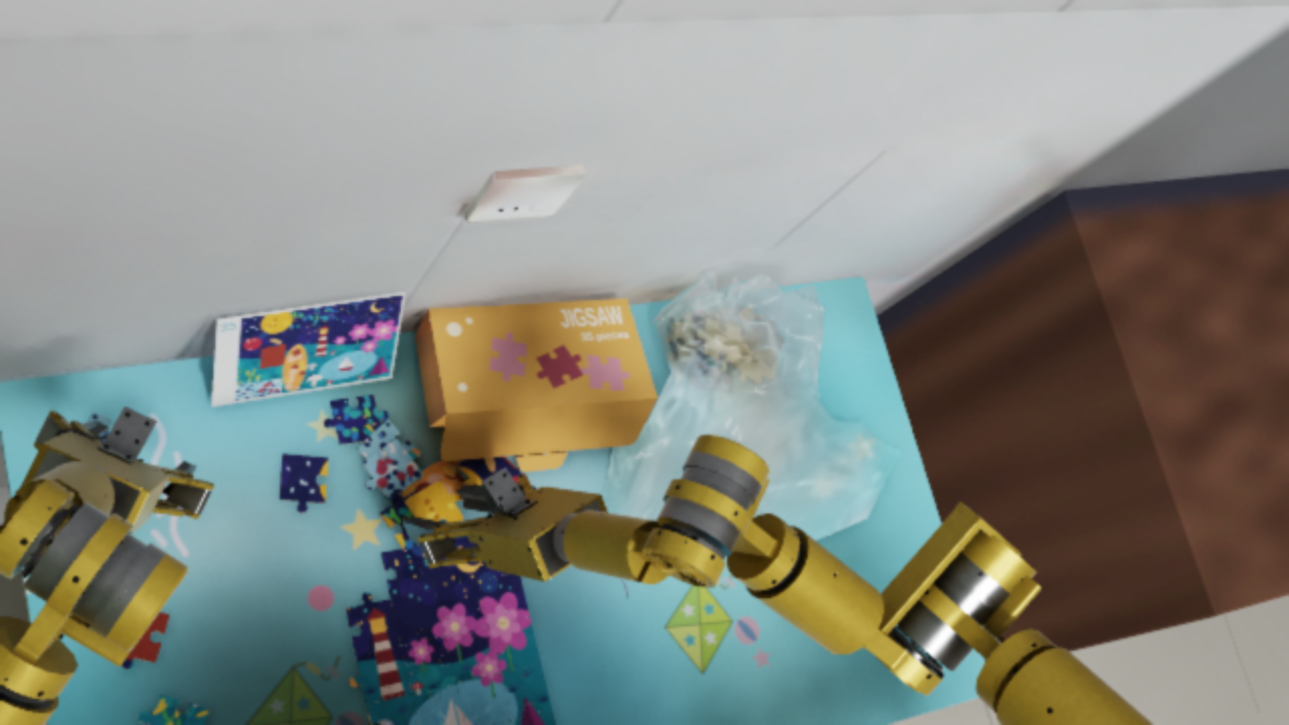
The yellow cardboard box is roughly 0.24 metres across.
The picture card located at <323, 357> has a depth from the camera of 1.41 metres.
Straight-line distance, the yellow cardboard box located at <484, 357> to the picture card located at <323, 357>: 0.16 metres.
